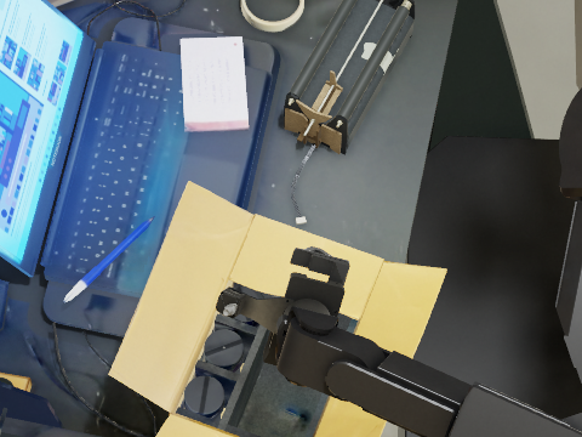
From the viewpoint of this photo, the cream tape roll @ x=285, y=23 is 9.8 feet away.
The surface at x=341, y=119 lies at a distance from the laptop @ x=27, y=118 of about 1.3 feet.
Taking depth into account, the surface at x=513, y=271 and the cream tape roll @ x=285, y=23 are 2.1 feet apart.
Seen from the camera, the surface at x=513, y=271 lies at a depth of 11.2 feet.
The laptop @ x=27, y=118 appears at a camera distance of 9.3 feet.
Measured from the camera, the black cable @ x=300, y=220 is 9.4 feet away.
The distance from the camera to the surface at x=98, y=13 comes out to 9.8 feet.
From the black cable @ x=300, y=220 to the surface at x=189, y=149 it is 0.6 feet.
